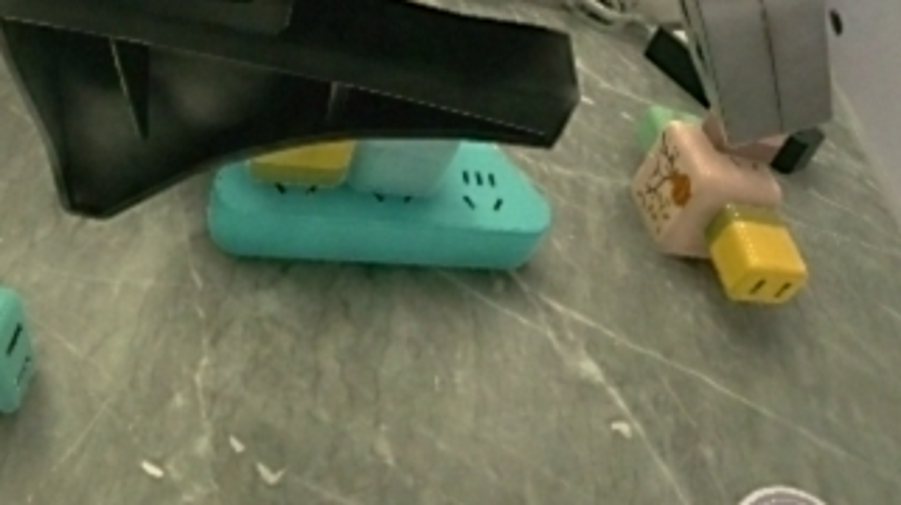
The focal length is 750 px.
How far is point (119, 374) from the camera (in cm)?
24.0
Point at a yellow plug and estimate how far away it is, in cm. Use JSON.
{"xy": [762, 259], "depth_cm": 35.5}
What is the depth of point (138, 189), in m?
0.150
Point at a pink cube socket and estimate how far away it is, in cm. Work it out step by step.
Location: (661, 194)
Opposite edges: (672, 251), (726, 156)
Size in the image = sqrt((726 - 672)**2 + (251 - 156)**2) = 109 px
Real size ~ 5.9 cm
Distance from the camera = focal length * real size / size in the image = 750 * 5.9 / 109 = 40.6 cm
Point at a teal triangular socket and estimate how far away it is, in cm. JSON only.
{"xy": [312, 217], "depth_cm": 29.0}
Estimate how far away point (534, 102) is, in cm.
11.8
